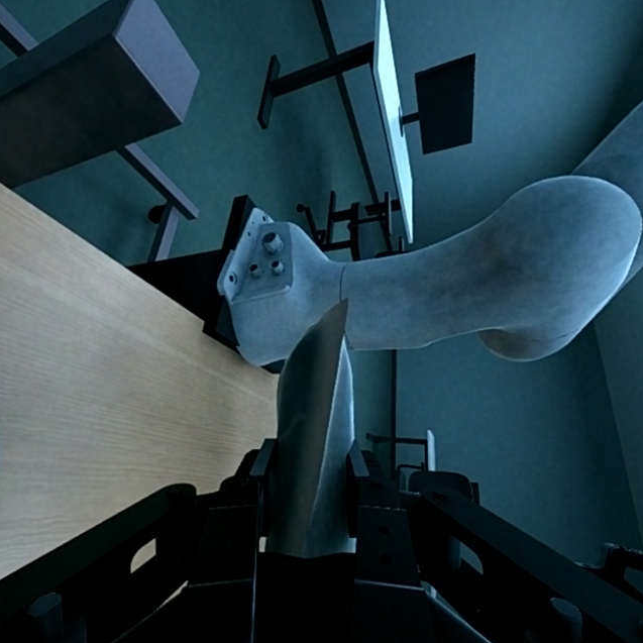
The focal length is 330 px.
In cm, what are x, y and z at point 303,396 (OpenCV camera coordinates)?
(-0.7, 3.2, 13.5)

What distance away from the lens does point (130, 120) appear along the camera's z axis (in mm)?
338

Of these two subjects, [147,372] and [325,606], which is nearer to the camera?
[325,606]

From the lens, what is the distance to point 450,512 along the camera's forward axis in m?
0.088

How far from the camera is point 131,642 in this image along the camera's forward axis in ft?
0.168

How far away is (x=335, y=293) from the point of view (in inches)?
14.68

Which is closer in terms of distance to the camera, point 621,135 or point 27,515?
point 27,515

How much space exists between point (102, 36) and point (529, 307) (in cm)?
41.2

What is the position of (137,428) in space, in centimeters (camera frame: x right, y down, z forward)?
(-16.6, 9.9, 29.0)

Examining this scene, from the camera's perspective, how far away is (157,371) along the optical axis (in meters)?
0.316

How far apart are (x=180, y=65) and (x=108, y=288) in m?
0.238

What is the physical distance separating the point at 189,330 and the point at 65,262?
5.29 inches

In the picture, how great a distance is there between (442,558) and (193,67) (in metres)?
0.458

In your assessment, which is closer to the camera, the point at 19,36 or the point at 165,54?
the point at 165,54

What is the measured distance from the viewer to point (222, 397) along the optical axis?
40.3 cm

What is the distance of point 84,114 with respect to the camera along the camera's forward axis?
33.6 centimetres

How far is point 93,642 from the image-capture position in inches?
2.63

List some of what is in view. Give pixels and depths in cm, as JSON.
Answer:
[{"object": "dark grey plastic bag", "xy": [321, 385], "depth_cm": 13.0}]
